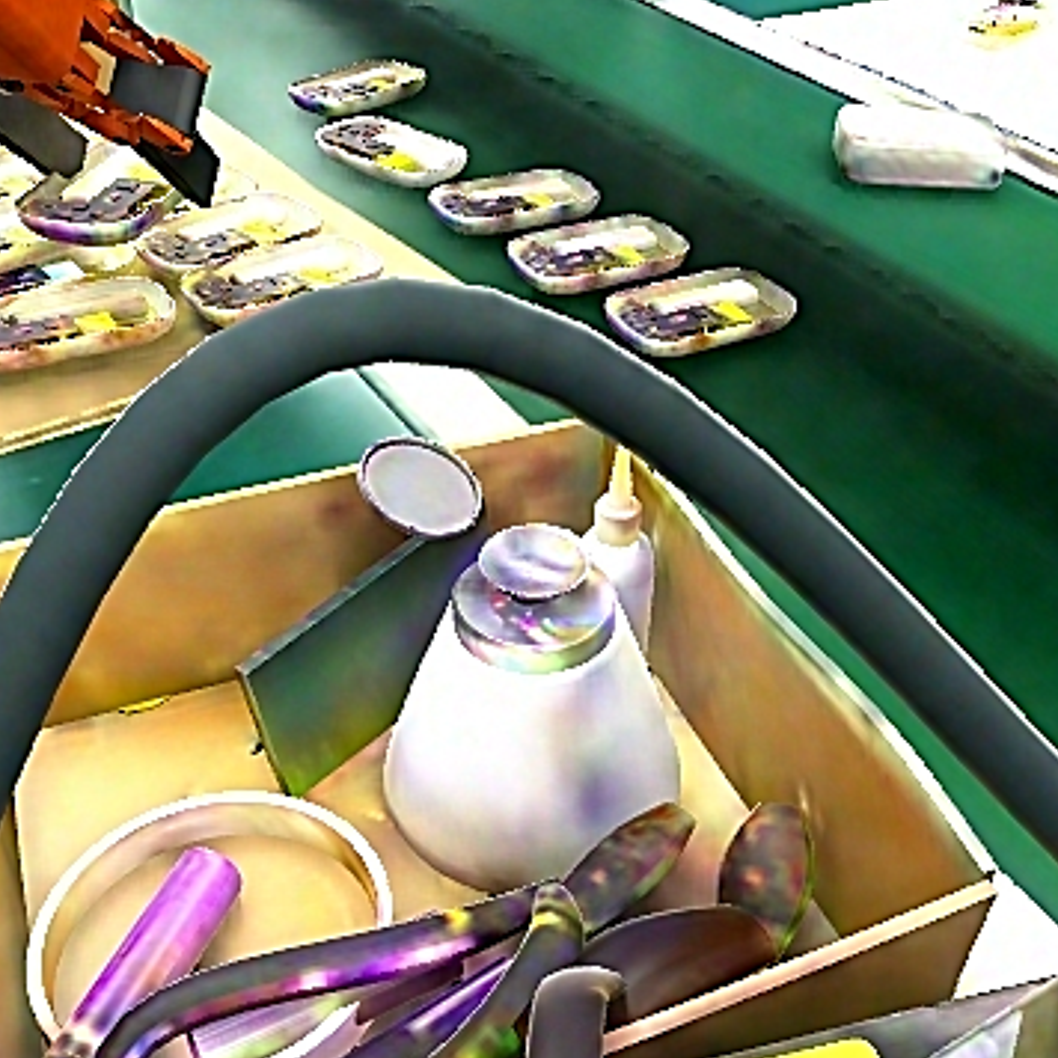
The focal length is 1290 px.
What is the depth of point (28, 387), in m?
0.512
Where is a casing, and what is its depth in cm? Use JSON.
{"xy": [123, 197], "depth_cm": 48.8}
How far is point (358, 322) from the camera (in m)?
0.069
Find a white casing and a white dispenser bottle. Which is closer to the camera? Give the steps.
White casing: at (910, 147), depth ≈ 72.3 cm
White dispenser bottle: at (530, 768), depth ≈ 31.8 cm
Comparison: 31.8 < 72.3
Closer to the camera: white dispenser bottle
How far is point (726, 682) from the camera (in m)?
0.354
